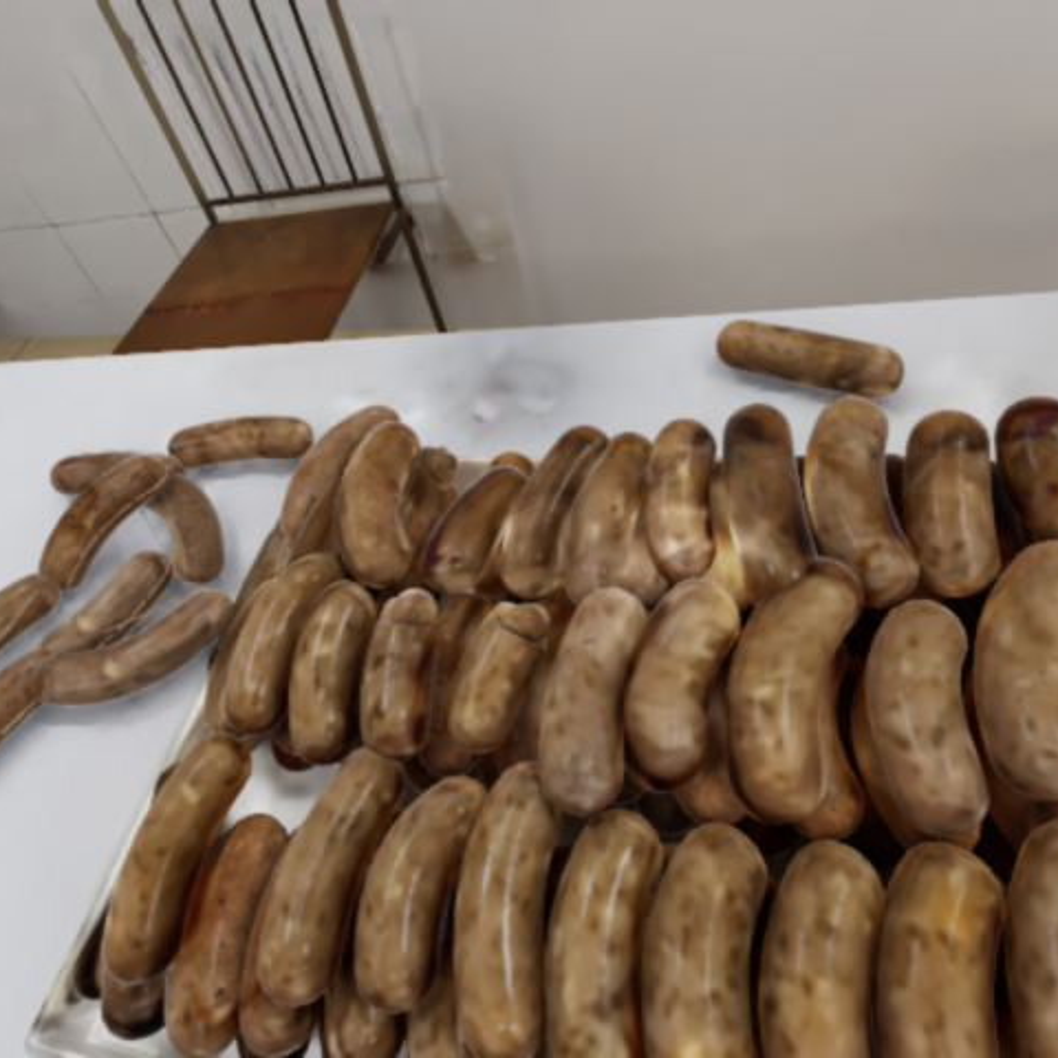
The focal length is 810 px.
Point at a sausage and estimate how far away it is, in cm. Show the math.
Location: (845, 360)
Edge pixels: (716, 340), (903, 377)
Apparent span = √((903 − 716)² + (377 − 340)²) = 191 px
Actual span ≈ 11.4 cm
Distance = focal length × actual span ÷ apparent span = 810 × 11.4 ÷ 191 = 48.3 cm
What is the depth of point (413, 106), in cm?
153.1
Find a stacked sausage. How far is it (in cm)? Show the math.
Location: (695, 649)
Edge pixels: (645, 789), (700, 579)
Apparent span = √((700 − 645)² + (789 − 579)²) = 217 px
Actual span ≈ 8.7 cm
Distance = focal length × actual span ÷ apparent span = 810 × 8.7 ÷ 217 = 32.5 cm
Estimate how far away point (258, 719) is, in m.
0.373
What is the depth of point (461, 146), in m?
1.566
